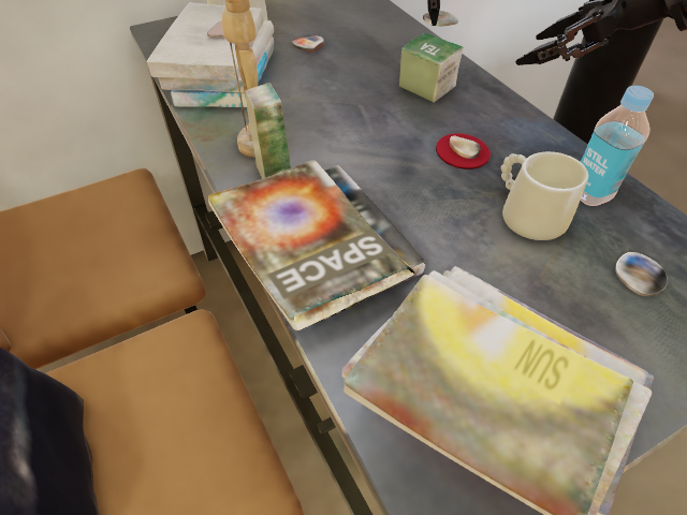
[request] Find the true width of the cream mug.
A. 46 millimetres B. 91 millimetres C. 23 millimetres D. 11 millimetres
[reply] B
